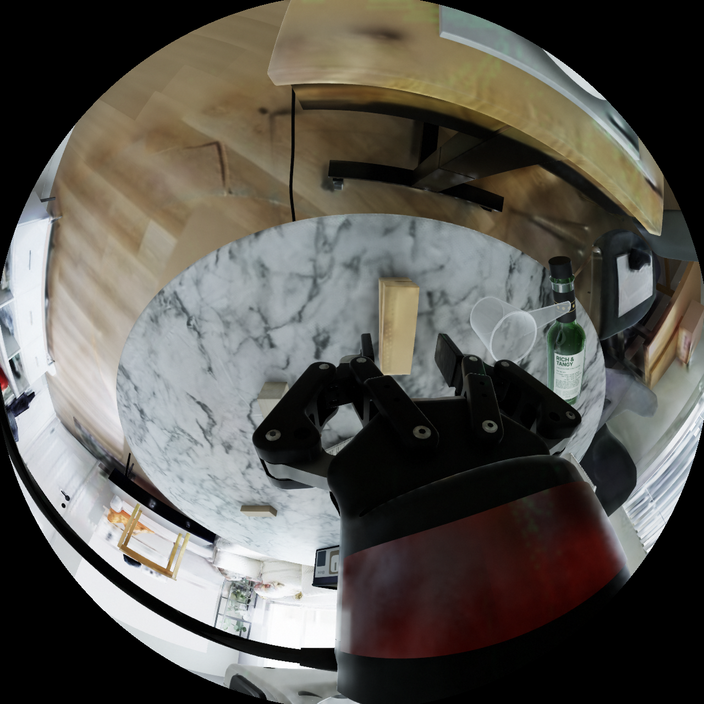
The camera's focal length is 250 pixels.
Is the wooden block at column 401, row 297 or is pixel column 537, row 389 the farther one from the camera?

the wooden block at column 401, row 297

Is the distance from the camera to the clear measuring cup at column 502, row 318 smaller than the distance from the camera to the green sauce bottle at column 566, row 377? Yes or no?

yes

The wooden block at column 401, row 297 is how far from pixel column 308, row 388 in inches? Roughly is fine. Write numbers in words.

four inches

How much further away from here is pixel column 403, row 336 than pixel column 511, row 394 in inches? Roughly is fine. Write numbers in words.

three inches

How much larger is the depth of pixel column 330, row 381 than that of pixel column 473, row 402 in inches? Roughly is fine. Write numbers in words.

one inch

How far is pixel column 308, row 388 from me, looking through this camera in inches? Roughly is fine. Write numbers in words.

four inches

